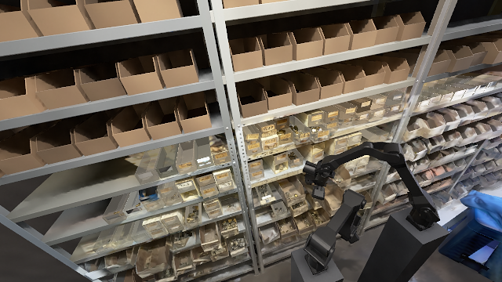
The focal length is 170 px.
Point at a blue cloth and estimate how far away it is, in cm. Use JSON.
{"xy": [495, 207], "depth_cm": 130.6}
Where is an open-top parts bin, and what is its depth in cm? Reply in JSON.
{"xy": [283, 188], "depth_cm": 120.2}
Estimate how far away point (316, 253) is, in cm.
62.5
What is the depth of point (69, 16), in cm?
49.6
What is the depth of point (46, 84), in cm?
61.8
